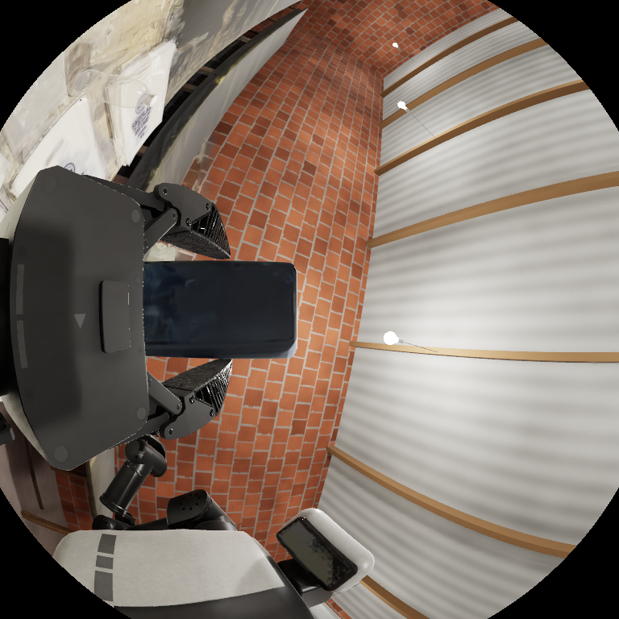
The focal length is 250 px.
Relative to the camera, the surface at (178, 272) sits at a depth of 17.3 cm.
The distance from the camera to the phone at (234, 309) is 18.7 cm.
From the lens, the clear empty bottle at (137, 93) is about 23.7 cm away.
The depth of the surface at (273, 294) is 19.8 cm.
The surface at (289, 529) is at a depth of 26.2 cm.
The surface at (149, 453) is at a depth of 47.5 cm.
